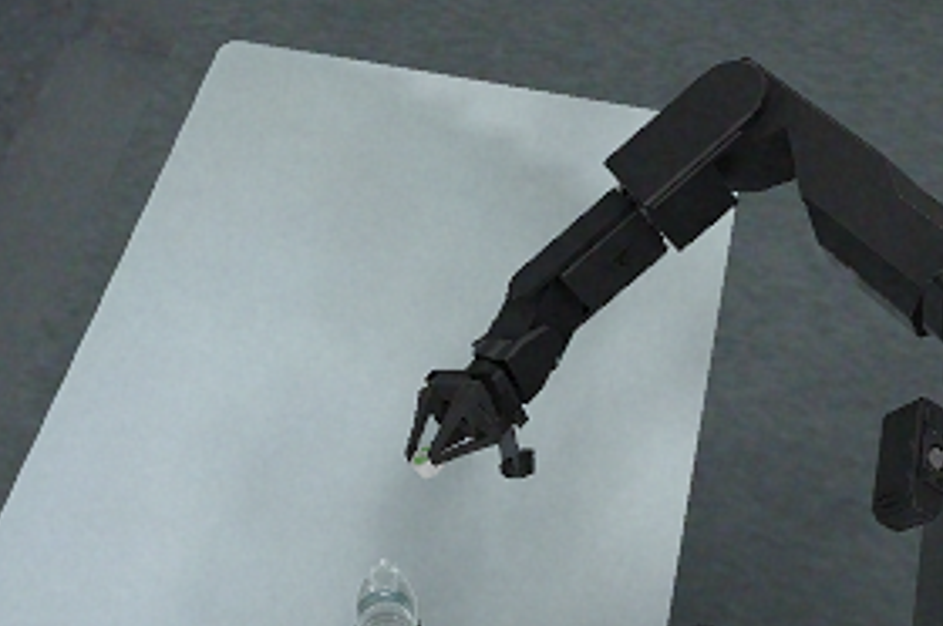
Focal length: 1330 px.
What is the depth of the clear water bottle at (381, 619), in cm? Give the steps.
True size ≈ 6.1 cm
Endpoints: (353, 619), (417, 619)
Size in pixels = 417 - 353 = 64 px
Distance = focal length * true size / size in pixels = 1330 * 6.1 / 64 = 126.8 cm
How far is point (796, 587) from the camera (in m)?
2.215
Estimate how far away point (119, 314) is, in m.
1.668
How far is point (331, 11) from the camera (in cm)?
297.5
